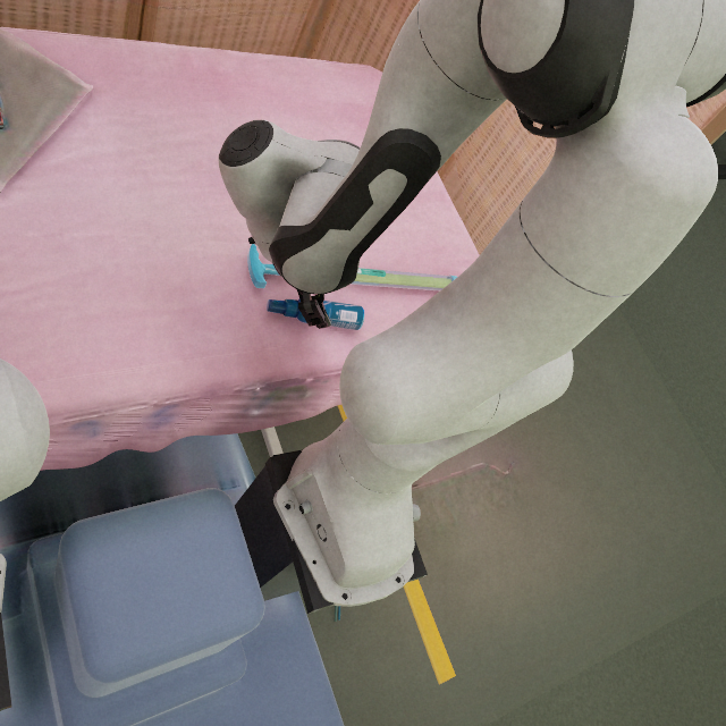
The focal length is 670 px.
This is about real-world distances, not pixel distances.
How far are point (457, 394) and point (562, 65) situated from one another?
10.62 inches

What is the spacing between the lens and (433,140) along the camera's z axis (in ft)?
1.922

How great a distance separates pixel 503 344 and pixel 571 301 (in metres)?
0.068

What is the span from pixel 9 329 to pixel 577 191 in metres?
0.730

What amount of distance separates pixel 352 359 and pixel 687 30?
0.346 m

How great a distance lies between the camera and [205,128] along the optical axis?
1.180 metres

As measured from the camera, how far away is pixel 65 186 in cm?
100.5

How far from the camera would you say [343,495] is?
802 millimetres

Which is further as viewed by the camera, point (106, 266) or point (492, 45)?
point (106, 266)

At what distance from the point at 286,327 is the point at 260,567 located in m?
0.368

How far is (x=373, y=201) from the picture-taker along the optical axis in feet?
2.074

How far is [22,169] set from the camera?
38.96 inches

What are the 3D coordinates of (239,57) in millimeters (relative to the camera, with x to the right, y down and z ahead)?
(-239, -595, 1312)

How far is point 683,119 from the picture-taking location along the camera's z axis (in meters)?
0.439

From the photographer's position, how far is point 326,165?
745 millimetres

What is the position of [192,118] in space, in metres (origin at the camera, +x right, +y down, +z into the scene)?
(-0.298, -0.427, 1.179)

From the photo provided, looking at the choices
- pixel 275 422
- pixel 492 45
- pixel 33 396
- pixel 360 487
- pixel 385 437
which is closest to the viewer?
pixel 492 45

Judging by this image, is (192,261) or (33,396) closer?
(33,396)

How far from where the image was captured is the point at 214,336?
3.223 ft

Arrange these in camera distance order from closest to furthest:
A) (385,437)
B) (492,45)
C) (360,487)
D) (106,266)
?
1. (492,45)
2. (385,437)
3. (360,487)
4. (106,266)

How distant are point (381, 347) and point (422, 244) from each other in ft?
2.331

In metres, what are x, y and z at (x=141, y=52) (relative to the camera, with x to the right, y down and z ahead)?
(-0.397, -0.556, 1.208)

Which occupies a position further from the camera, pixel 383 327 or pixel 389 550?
pixel 383 327
